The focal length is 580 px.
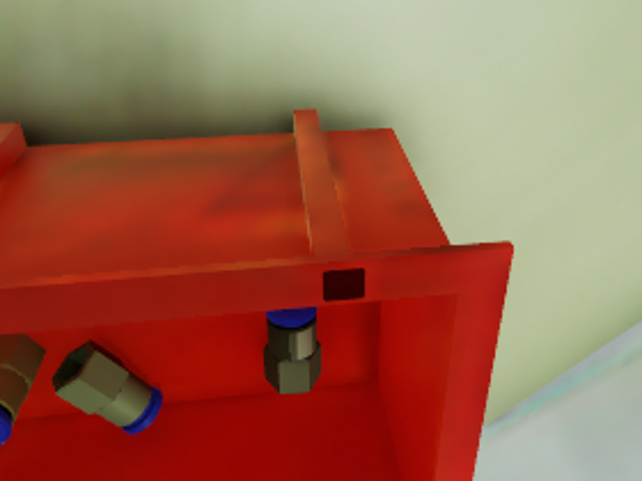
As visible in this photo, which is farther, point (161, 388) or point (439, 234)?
point (161, 388)

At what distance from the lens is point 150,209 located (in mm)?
122

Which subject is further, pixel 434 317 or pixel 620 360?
pixel 620 360

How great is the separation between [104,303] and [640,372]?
0.596ft

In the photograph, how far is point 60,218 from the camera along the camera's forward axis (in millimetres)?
120

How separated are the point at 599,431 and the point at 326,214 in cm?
15.0

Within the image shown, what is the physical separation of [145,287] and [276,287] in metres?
0.020

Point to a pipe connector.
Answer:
(90, 392)

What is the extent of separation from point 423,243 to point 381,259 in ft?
0.058

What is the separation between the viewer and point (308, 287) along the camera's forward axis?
9.5 centimetres

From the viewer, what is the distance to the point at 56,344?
18.2 cm

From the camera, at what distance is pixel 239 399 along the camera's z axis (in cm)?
19.9

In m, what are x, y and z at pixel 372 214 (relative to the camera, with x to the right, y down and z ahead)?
(0.011, -0.005, 0.118)

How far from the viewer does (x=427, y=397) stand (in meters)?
0.128

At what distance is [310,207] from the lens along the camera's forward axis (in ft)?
0.354

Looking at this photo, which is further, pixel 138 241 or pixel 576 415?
pixel 576 415

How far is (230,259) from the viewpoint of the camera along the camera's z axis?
10.6 centimetres

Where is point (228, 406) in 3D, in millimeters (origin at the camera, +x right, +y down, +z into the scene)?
(-30, 55, 197)
